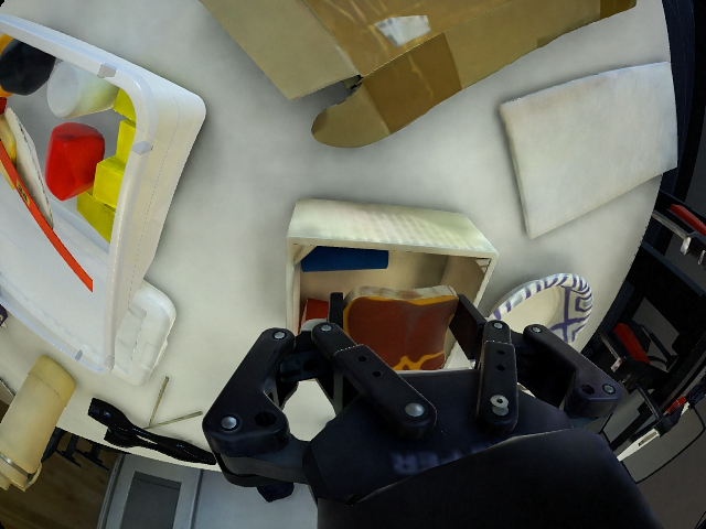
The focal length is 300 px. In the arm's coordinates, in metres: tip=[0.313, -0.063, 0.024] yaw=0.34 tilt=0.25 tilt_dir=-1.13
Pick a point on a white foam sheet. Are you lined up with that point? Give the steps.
White foam sheet: at (557, 135)
Where the gripper would land: (385, 263)
Error right in the picture ~ 0.135 m
Error up in the picture ~ 0.104 m
Picture right, in the arm's axes = (cos(yaw), sin(yaw)) = (cos(0.34), sin(0.34)) = (0.943, 0.333)
Picture up, in the arm's axes = (-sin(yaw), cos(yaw)) = (-0.333, 0.943)
Move = error right * picture right + error up * picture up = 0.135 * (0.943, 0.333) + 0.104 * (-0.333, 0.943) = (0.093, 0.143) m
Goal = tip + move = (0.313, -0.063) + (0.093, 0.143) = (0.406, 0.080) m
Length of the move = sqrt(0.093**2 + 0.143**2) = 0.171 m
Lined up (within 0.02 m)? 0.171 >= 0.02, so no
